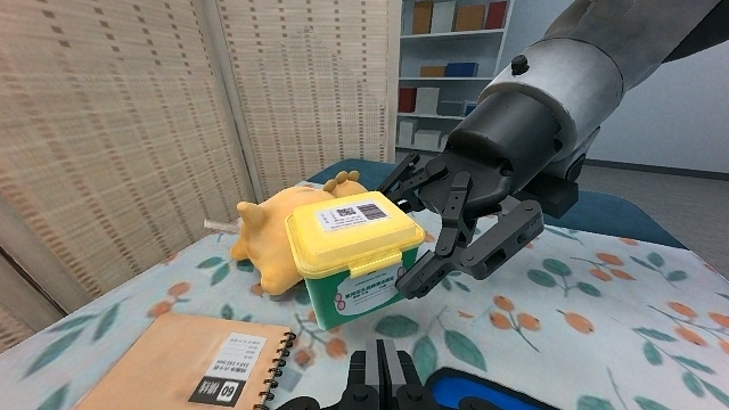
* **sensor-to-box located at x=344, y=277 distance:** 6 inches
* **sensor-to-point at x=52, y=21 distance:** 13 inches
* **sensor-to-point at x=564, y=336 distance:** 9 inches
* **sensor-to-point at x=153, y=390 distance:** 7 inches
